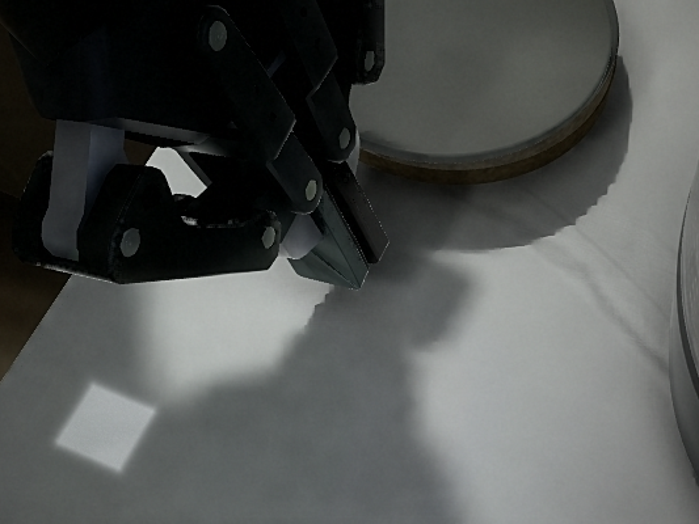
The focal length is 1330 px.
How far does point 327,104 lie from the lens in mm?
310

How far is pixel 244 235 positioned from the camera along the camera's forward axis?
11.47 inches

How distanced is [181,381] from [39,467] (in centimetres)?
4.2

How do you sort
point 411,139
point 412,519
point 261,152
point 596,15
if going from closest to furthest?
1. point 261,152
2. point 412,519
3. point 411,139
4. point 596,15

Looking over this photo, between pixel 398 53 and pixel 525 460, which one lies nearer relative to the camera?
pixel 525 460

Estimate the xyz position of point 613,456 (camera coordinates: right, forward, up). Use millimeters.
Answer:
(68, 342, -50)

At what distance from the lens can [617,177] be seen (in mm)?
393

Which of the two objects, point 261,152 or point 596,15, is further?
point 596,15

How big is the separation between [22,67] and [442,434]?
14.9 centimetres

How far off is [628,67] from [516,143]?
2.89 inches

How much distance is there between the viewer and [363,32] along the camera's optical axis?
0.317 meters

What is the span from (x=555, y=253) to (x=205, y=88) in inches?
5.44

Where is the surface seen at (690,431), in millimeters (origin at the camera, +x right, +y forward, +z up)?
(84, 328, -42)

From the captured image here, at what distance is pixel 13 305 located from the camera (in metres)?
1.441

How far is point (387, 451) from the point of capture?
34.3 centimetres

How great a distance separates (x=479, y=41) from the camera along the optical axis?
15.15 inches

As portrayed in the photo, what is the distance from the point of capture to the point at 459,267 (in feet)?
1.229

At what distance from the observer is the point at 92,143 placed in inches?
10.16

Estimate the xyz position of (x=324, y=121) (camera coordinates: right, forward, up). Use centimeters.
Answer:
(-0.6, 31.0, 3.3)

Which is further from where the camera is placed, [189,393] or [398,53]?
[398,53]

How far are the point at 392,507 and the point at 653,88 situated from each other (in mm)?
162

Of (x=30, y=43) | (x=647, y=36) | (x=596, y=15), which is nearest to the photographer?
(x=30, y=43)
